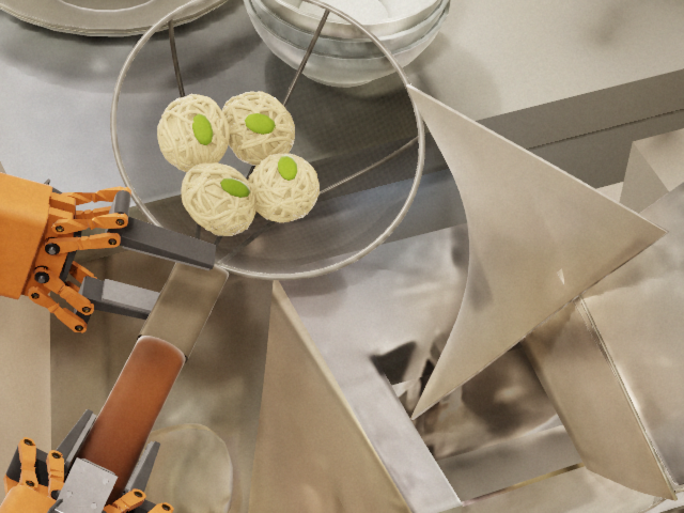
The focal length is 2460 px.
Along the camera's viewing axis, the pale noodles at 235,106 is 181 cm out.
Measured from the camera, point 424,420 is 182 cm away.
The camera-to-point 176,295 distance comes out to 169 cm.
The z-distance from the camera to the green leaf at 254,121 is 180 cm.
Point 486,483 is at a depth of 185 cm.
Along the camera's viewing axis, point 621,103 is 205 cm out.
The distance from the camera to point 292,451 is 190 cm.
